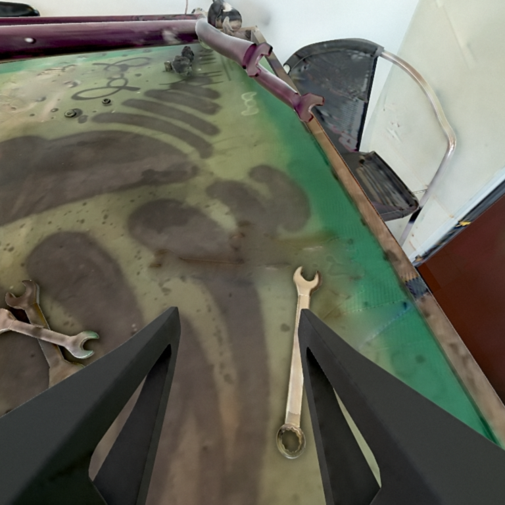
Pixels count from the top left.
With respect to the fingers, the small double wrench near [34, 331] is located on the left.
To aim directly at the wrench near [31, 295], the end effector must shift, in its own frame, down.
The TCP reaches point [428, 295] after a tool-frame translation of 20.8 centimeters right, 10.5 centimeters down and 15.1 centimeters forward.
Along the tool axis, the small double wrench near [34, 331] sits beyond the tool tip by 11.0 centimeters.
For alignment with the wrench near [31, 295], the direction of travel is left.
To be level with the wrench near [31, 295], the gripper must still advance 14.9 centimeters.
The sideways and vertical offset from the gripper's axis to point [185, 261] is 7.1 centimeters left and 9.3 centimeters down.
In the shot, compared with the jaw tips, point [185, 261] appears higher.
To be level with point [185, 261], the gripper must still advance 19.5 centimeters.
